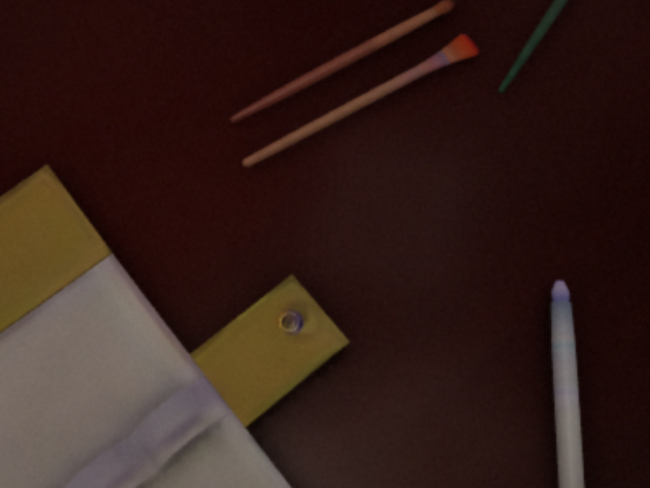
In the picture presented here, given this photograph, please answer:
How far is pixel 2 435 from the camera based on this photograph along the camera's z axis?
245mm

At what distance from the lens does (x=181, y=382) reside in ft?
0.818

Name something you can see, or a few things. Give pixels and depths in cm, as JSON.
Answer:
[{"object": "green brush", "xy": [536, 36], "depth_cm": 30.2}, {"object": "orange-tipped makeup brush", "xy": [463, 47], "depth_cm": 30.0}]

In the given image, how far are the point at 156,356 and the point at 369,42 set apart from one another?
5.81 inches

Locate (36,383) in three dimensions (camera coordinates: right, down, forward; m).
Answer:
(-0.093, 0.045, 0.252)

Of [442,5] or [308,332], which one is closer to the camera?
[308,332]

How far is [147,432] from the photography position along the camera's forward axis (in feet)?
0.781

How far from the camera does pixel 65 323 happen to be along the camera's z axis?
0.259 meters

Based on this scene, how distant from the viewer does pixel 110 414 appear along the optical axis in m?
0.247

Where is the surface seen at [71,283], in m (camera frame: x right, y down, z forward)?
(-0.086, 0.013, 0.264)

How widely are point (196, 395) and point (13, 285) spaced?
7.6cm

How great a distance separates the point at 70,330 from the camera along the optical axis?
258 mm

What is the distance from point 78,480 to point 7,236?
0.299 feet

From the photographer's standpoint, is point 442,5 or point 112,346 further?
point 442,5

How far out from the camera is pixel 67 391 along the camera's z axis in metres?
0.250

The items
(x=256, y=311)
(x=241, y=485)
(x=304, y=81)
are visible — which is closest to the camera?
(x=241, y=485)

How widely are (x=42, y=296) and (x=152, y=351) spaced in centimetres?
4.3

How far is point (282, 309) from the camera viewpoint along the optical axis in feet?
0.839
